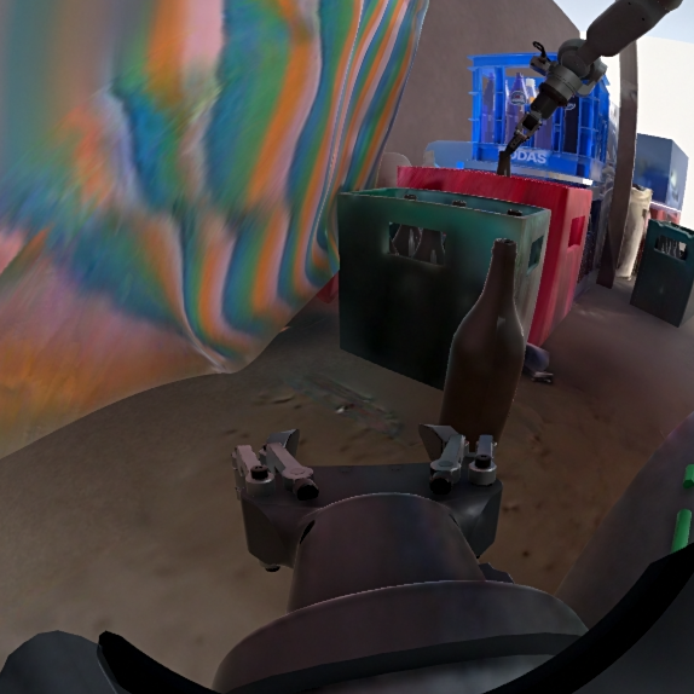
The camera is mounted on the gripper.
### farther from camera: the green crate seen at (657,277) or the point at (643,543)?
a) the green crate seen at (657,277) b) the point at (643,543)
a) the green crate seen at (657,277)

### Check whether the distance from the camera to the point at (271,71) is below 20 centimeters.
a) Yes b) No
b) No

### What depth does the camera see the point at (186,219) at?
a) 25.7 centimeters b) 12.7 centimeters
a) 25.7 centimeters

### Compute the depth of the point at (185,295) in camera coordinates.
a) 29.5 centimeters b) 57.8 centimeters
a) 29.5 centimeters

### If you measured from the camera, would the point at (275,473) or the point at (374,173) be closer?
a) the point at (275,473) b) the point at (374,173)
a) the point at (275,473)

### Tell me how far it is between the point at (374,173) and the green crate seen at (657,277).
a) 204.3 centimeters b) 94.9 centimeters c) 44.1 centimeters
b) 94.9 centimeters

### I'd like the distance from the camera to the point at (246,643).
a) 3.7 centimeters b) 2.0 centimeters c) 12.8 centimeters d) 6.9 centimeters
a) 3.7 centimeters

### Measure the straight-line distance from the point at (186,219) to the point at (271,71).
a) 4.3 centimeters b) 14.5 centimeters c) 7.9 centimeters
b) 14.5 centimeters

